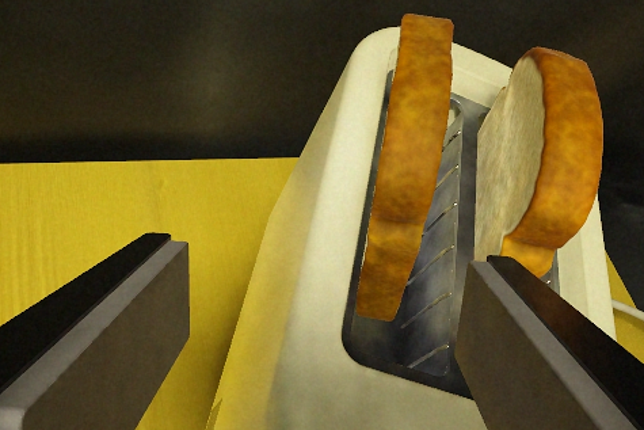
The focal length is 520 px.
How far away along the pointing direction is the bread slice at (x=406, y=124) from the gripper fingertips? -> Estimated 69 millimetres.
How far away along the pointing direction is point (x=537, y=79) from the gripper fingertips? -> Estimated 108 millimetres.
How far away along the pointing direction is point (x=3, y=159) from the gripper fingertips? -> Estimated 250 millimetres.
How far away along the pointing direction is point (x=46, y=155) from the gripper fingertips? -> Estimated 260 millimetres.
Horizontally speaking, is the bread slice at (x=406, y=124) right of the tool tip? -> yep
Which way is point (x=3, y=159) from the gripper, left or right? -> Left.
